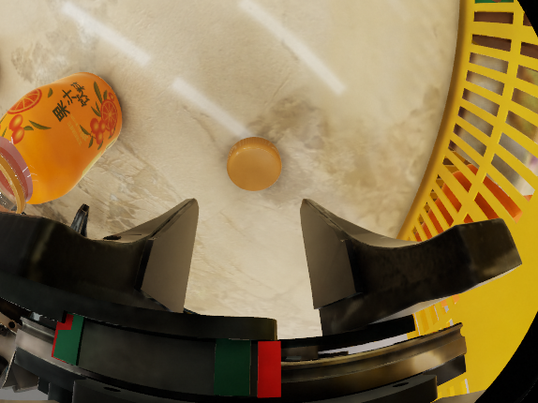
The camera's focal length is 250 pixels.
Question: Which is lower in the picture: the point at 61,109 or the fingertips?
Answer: the fingertips

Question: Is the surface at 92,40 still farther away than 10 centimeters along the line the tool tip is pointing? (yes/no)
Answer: no

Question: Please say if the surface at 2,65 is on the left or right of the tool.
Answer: left

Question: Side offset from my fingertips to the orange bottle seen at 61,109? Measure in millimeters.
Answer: left by 103 millimeters

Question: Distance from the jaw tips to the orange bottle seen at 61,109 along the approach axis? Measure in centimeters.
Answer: 1.3 centimeters

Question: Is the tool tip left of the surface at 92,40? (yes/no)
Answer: no

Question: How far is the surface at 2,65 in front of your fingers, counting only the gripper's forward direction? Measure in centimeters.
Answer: 8.1 centimeters

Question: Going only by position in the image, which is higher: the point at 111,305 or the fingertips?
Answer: the fingertips

